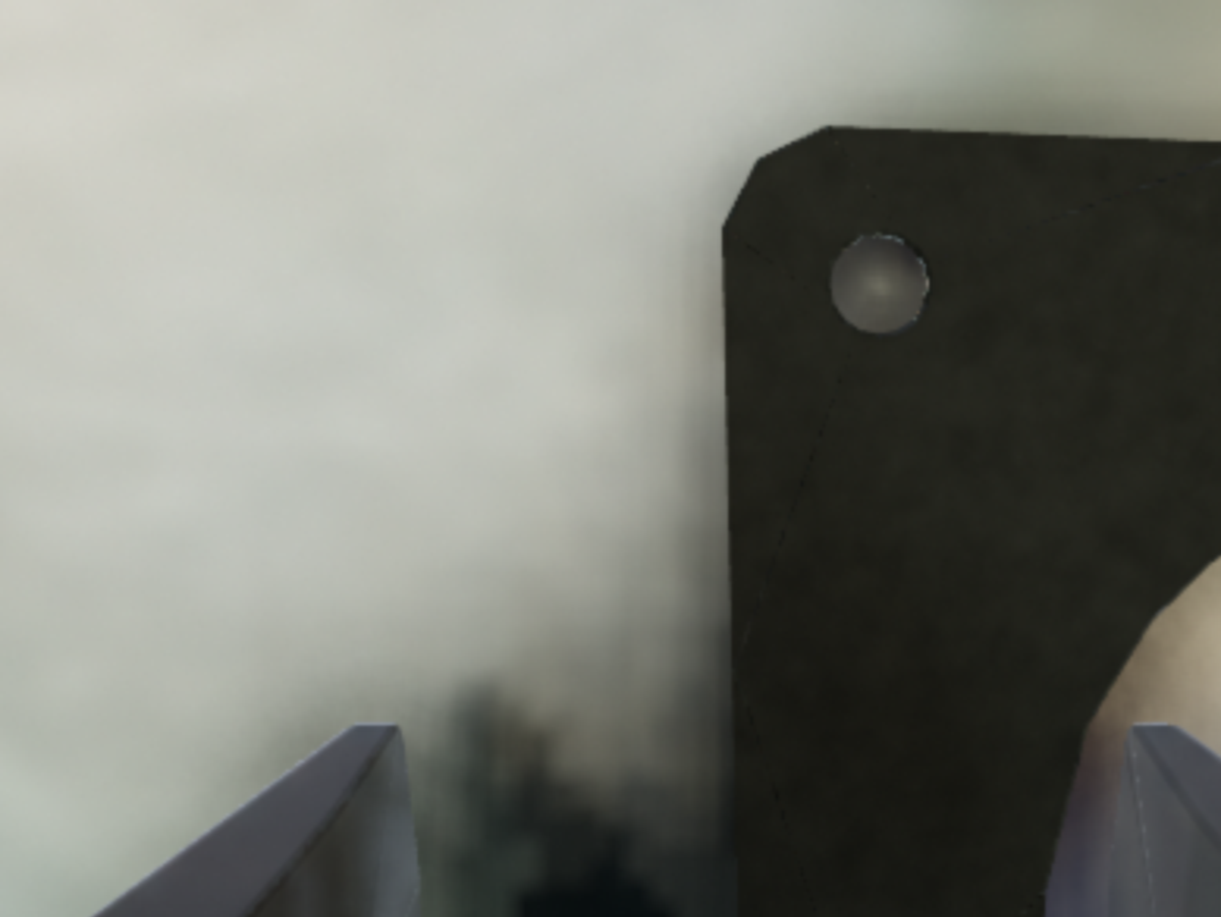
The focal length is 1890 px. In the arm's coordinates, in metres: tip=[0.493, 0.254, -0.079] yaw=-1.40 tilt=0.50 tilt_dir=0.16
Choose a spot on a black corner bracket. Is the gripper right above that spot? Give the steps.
Black corner bracket: at (974, 485)
Spot straight below the gripper: (764, 776)
Offset right in the picture ~ 0.013 m
Offset up in the picture ~ 0.019 m
Picture right, in the arm's axes = (cos(yaw), sin(yaw)) = (cos(-1.40), sin(-1.40)) = (0.170, -0.985)
Picture up, in the arm's axes = (-sin(yaw), cos(yaw)) = (0.985, 0.170)
Move = offset right * picture right + offset up * picture up = 0.013 * (0.170, -0.985) + 0.019 * (0.985, 0.170) = (0.021, -0.010) m
New position = tip + move = (0.493, 0.254) + (0.021, -0.010) = (0.514, 0.244) m
Length of the move = sqrt(0.021**2 + (-0.010)**2) = 0.023 m
Lined up (within 0.02 m)? 0.023 >= 0.02, so no
